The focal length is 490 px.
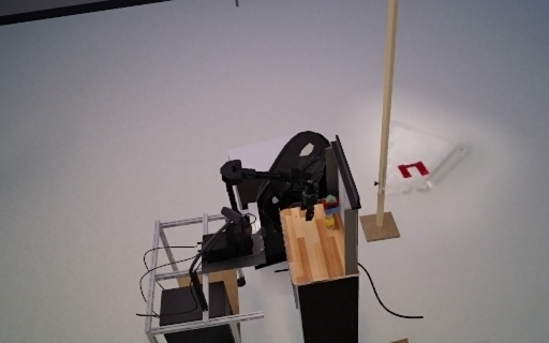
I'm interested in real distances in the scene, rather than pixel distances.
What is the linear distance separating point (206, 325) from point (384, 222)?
4.213 feet

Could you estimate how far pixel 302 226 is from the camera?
203.3cm

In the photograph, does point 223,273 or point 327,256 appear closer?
point 327,256

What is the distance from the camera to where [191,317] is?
1.839m

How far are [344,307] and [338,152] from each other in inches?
24.89

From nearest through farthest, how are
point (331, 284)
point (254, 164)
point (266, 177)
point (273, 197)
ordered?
point (266, 177), point (331, 284), point (273, 197), point (254, 164)

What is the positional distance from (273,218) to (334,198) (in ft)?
1.530

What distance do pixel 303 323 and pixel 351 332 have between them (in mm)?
235

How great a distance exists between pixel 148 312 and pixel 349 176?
2.890 ft

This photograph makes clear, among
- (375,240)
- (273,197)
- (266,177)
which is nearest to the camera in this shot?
(266,177)

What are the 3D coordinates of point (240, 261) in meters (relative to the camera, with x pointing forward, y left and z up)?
(1.910, 0.131, -0.348)

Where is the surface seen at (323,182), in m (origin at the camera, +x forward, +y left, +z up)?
(2.278, -0.226, -0.052)

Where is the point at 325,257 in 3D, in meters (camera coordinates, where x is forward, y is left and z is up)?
(1.901, -0.197, -0.334)

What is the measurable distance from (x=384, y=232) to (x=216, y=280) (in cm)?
94.1

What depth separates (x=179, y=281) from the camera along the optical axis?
92.33 inches

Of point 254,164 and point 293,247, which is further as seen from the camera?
point 254,164

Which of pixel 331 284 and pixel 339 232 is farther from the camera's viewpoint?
pixel 339 232

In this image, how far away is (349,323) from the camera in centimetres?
204.0

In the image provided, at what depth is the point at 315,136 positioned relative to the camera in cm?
252.6

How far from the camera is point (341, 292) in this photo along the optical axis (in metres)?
1.890

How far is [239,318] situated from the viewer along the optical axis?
69.07 inches

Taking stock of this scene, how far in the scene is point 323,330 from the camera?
205.6 centimetres

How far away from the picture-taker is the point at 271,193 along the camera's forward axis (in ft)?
7.327
